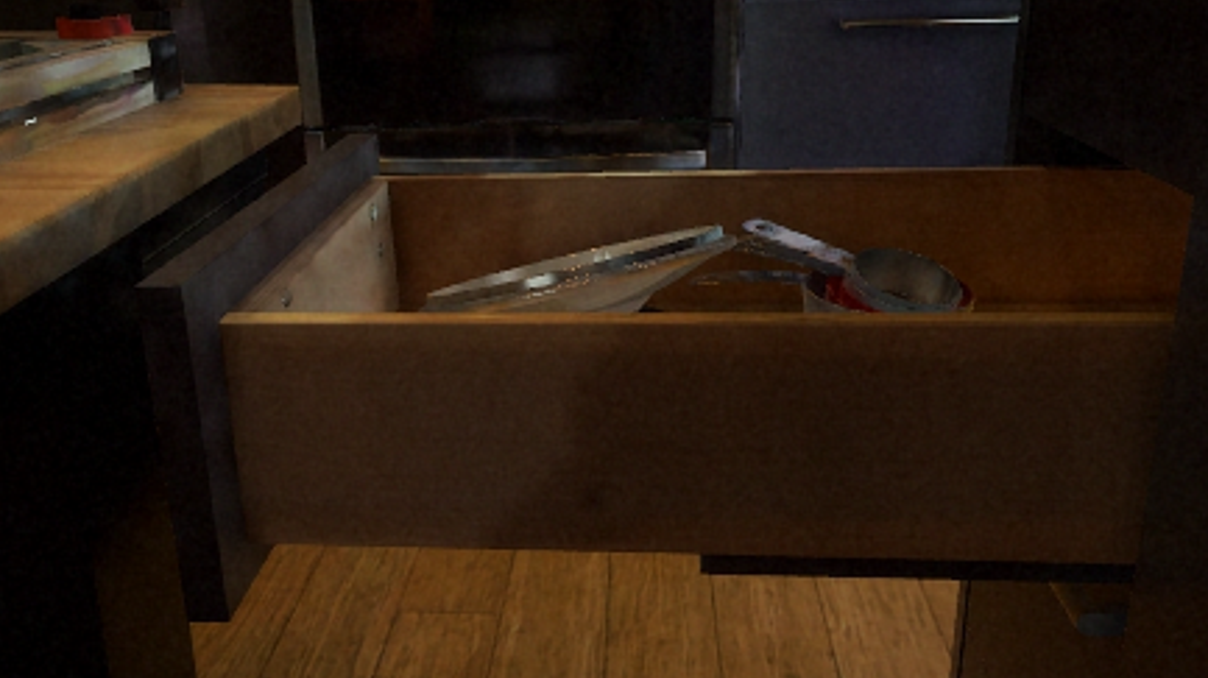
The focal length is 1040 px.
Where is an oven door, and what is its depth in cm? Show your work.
Pixel: (537, 43)
Edge pixels: (296, 36), (736, 26)
Span in pixels = sqrt((736 - 296)^2 + (36 - 26)^2) = 440 px
Actual span: about 73.0 cm
Depth = focal length * actual span / span in pixels = 1040 * 73.0 / 440 = 172.5 cm
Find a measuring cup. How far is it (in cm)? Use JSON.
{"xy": [902, 277], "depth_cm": 58.3}
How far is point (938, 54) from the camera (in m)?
1.756
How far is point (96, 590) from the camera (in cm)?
43.0
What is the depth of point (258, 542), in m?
0.461
